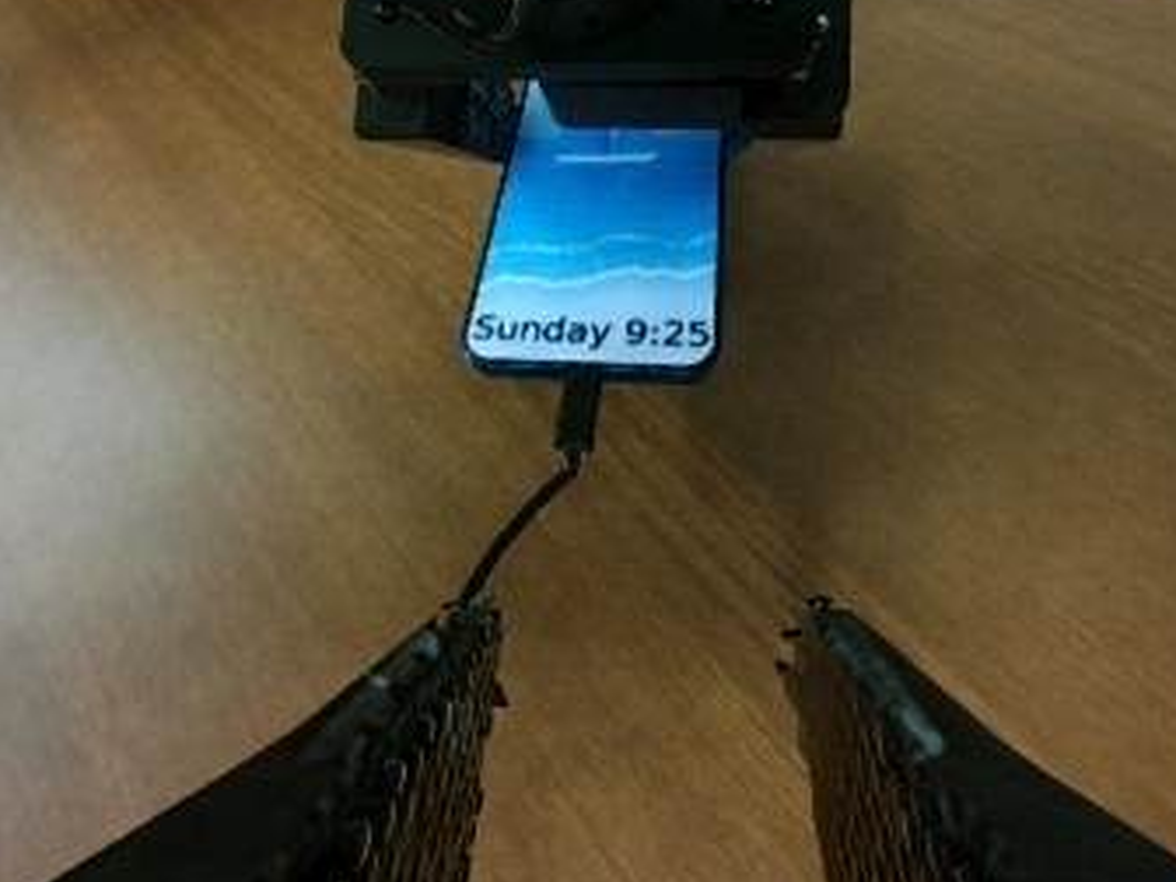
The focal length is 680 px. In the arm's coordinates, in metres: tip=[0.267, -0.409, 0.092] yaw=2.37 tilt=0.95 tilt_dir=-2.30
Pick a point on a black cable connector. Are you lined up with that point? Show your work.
Black cable connector: pixel (572, 421)
Where the gripper would land, going straight down: (668, 717)
Gap right in the picture: about -0.024 m
Gap up in the picture: about 0.066 m
Picture right, in the arm's axes = (cos(yaw), sin(yaw)) = (cos(2.37), sin(2.37)) = (-0.717, 0.697)
Picture up, in the arm's axes = (-sin(yaw), cos(yaw)) = (-0.697, -0.717)
Move = gap right * picture right + gap up * picture up = -0.024 * (-0.717, 0.697) + 0.066 * (-0.697, -0.717) = (-0.029, -0.064) m
Target = tip + move = (0.267, -0.409) + (-0.029, -0.064) = (0.238, -0.473) m
Length of the move = sqrt((-0.029)^2 + (-0.064)^2) = 0.070 m
Lined up (within 0.02 m)? 0.070 >= 0.02, so no
